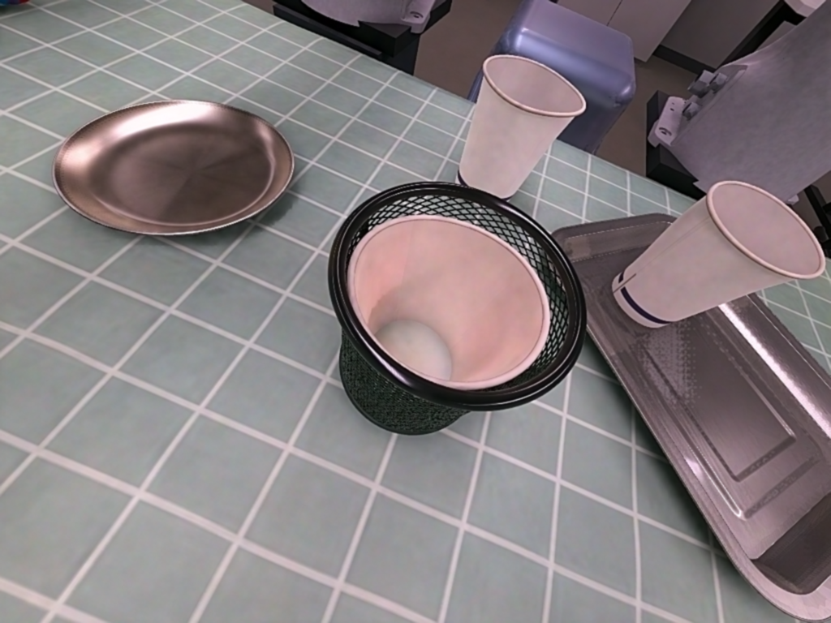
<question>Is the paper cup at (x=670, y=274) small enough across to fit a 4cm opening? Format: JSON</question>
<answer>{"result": false}</answer>
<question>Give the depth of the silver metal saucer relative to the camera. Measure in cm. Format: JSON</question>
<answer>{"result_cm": 21.8}</answer>
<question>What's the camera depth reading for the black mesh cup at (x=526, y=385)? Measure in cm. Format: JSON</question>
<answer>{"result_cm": 9.1}</answer>
